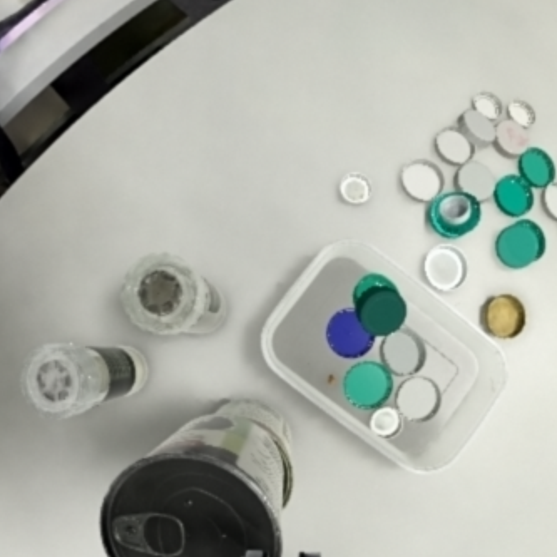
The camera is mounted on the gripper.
Let me know whether the gold bottle cap @ (505, 327) is farther from the camera than 200 mm.
Answer:
Yep
closest to cam between the tin can @ (164, 541) and the white cap @ (417, 400)?
Answer:
Looks like the tin can.
Check whether the distance from the camera to the spot at (253, 444) is below 88 mm.
Answer:
Nope
Which is further off, the spot at (34, 136) or the spot at (156, 290)?
Answer:
My answer is the spot at (34, 136).
How far from the spot at (156, 290) is the gold bottle cap @ (505, 327)?
Answer:
They're about 302 mm apart.
For my depth test, please say which of the spot at (82, 102) and the spot at (72, 119) is the farther object.
Answer:
It's the spot at (72, 119).
Is the spot at (382, 430) nearer than 880 mm to the camera or not?
Answer:
Yep
Report the depth value at the spot at (447, 223).
Answer:
368 mm, roughly.
